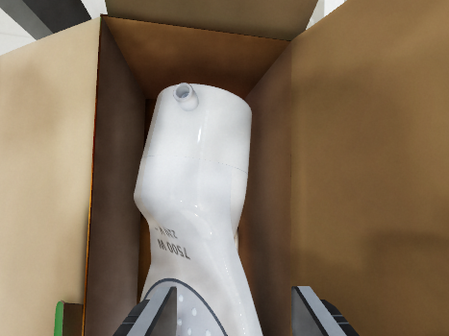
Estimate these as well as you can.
fingertip-nearest of pixel (21, 197), pixel (108, 216) ... pixel (108, 216)
